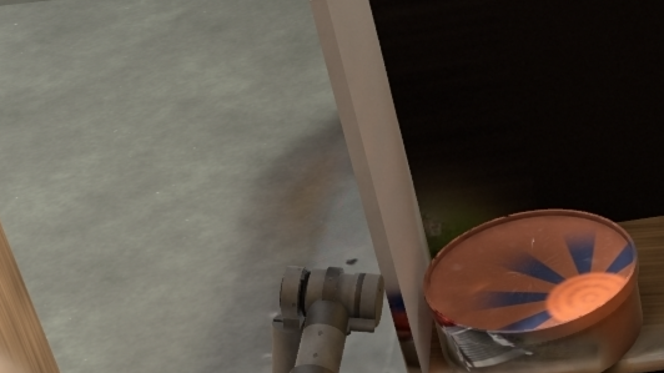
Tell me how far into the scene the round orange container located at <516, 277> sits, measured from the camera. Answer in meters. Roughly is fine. ~1.9 meters
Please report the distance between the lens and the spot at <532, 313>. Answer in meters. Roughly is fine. ~1.9 meters
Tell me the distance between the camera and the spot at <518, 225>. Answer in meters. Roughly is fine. ~2.0 meters
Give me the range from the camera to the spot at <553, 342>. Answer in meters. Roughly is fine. ~1.8 meters
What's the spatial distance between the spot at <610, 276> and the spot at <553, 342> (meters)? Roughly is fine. ~0.1 meters
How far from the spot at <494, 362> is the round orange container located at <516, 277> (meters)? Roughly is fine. ~0.1 meters
